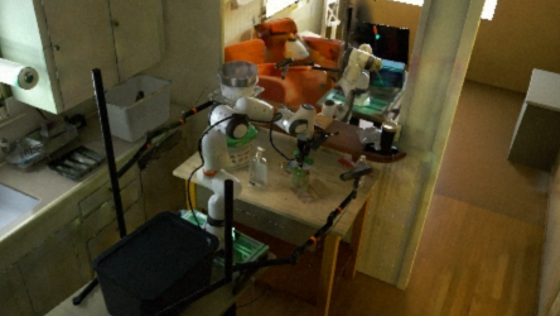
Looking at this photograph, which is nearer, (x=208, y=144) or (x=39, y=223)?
(x=208, y=144)

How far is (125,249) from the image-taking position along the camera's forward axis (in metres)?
2.231

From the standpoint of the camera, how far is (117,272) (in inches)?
83.51

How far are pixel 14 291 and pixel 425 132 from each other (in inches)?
90.83

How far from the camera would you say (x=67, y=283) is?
9.725ft

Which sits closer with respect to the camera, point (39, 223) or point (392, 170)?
point (39, 223)

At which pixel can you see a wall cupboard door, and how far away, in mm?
(128, 8), 2999 mm

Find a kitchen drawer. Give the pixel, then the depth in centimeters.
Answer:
(102, 219), 306.6 centimeters

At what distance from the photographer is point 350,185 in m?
2.927

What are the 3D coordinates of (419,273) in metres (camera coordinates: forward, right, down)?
(3.601, 0.989, 0.818)

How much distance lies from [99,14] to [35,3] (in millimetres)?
400

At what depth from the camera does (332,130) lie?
3115 millimetres

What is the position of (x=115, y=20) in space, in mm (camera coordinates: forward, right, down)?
(2938, -927, -771)

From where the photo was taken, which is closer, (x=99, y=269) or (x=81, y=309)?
(x=99, y=269)

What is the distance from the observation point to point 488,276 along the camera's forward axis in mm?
3613

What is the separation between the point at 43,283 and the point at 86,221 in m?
0.390

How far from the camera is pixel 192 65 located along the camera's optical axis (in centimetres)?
339.3

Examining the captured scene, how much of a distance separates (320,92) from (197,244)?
264.3cm

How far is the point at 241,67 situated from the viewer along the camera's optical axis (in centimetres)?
332.6

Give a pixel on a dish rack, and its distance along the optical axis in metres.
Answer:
(42, 147), 2.928 metres
